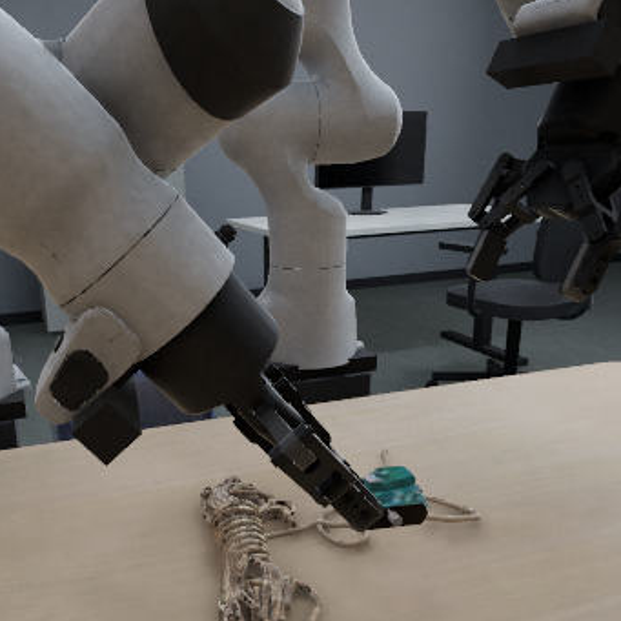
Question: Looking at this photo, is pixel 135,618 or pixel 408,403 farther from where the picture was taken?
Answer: pixel 408,403

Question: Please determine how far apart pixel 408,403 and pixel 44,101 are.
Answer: ~66.2 cm

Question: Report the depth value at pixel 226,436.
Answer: ~75.3 cm

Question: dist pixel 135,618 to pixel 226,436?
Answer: ~31.6 cm

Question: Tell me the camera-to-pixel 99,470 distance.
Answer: ~65.9 cm

